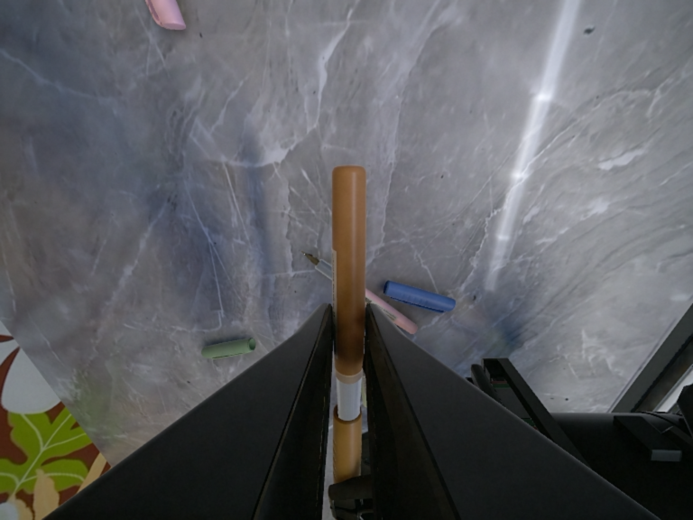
<question>Give me the depth of the green pen cap at pixel (236, 347). Measure in mm. Just the number.</question>
<answer>252</answer>
<question>Is it more than 400 millimeters from the camera to the blue pen cap at pixel (431, 304)?</question>
<answer>no</answer>
<question>Where along the depth axis is the brown pen at pixel (344, 298), counting from the camera in mm? Just the number.</question>
<answer>80</answer>
<question>From this vantage point, how far off is the pink pen cap at pixel (163, 14) in mm? Just the number.</question>
<answer>140</answer>
<question>Seen from the camera, which is farther off, the spot at (75, 286) or the spot at (355, 298)?</question>
<answer>spot at (75, 286)</answer>
<question>From this vantage point, how far off is the spot at (219, 0) in mm? Just the number.</question>
<answer>145</answer>
<question>Find which of the spot at (26, 461) and the spot at (461, 319) lies farther from the camera.</question>
<answer>spot at (26, 461)</answer>
<question>Give me the depth of the spot at (78, 420). Measure in mm. Just the number.</question>
<answer>377</answer>
